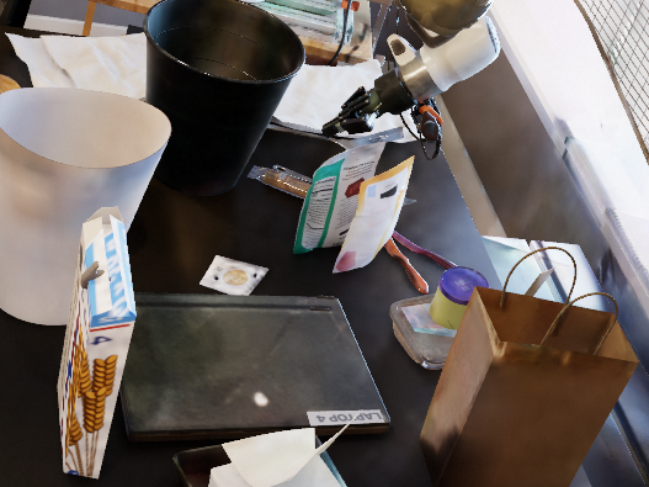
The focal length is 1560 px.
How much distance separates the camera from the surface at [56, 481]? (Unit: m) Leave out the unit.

2.08

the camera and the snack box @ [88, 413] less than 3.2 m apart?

Yes

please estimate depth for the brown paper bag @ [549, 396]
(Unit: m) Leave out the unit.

2.20

